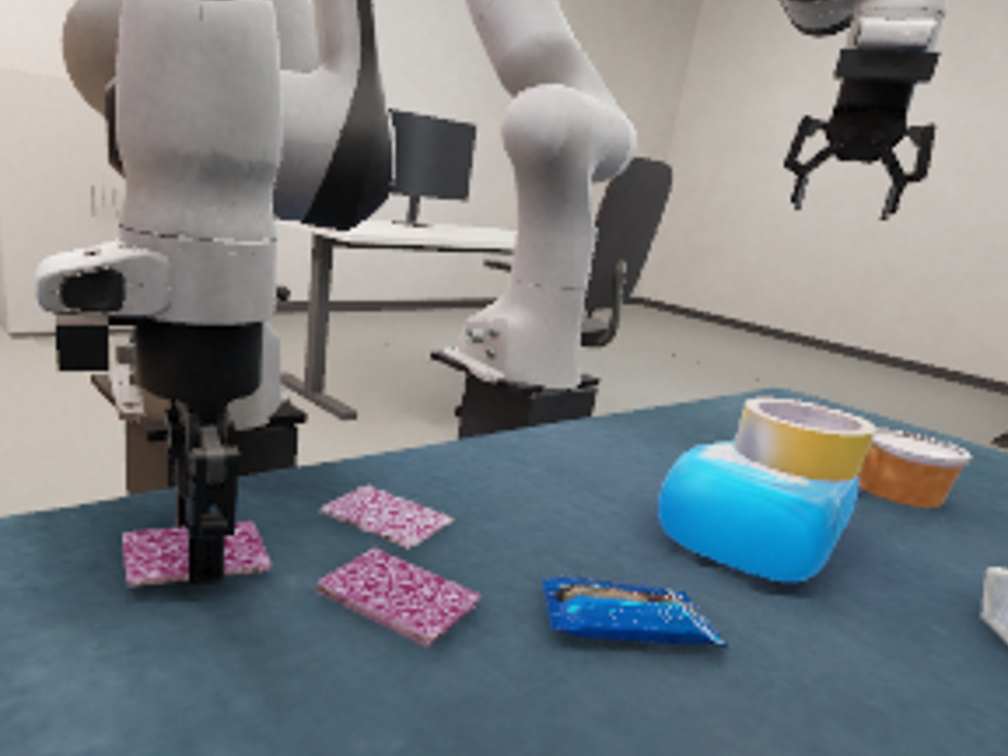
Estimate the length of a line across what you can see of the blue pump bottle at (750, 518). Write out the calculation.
True span ≈ 8.4 cm
Edges: (737, 566), (766, 466)
Span in pixels = √((766 - 737)² + (566 - 466)²) = 104 px
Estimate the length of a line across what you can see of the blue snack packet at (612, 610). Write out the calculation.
True span ≈ 10.7 cm
Edges: (546, 602), (709, 624)
Span in pixels = √((709 - 546)² + (624 - 602)²) = 164 px
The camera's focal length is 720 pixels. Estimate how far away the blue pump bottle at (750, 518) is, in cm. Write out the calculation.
Depth = focal length × true span / span in pixels = 720 × 8.4 / 104 = 58.2 cm
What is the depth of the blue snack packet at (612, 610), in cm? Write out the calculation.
Depth = focal length × true span / span in pixels = 720 × 10.7 / 164 = 47.0 cm
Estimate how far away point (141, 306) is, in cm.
38.9
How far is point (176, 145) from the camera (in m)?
0.364
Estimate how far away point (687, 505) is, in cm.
57.4
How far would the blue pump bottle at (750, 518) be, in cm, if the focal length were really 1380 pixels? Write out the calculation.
Depth = focal length × true span / span in pixels = 1380 × 8.4 / 104 = 111.5 cm
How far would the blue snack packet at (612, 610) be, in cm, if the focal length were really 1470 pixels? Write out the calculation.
Depth = focal length × true span / span in pixels = 1470 × 10.7 / 164 = 95.9 cm
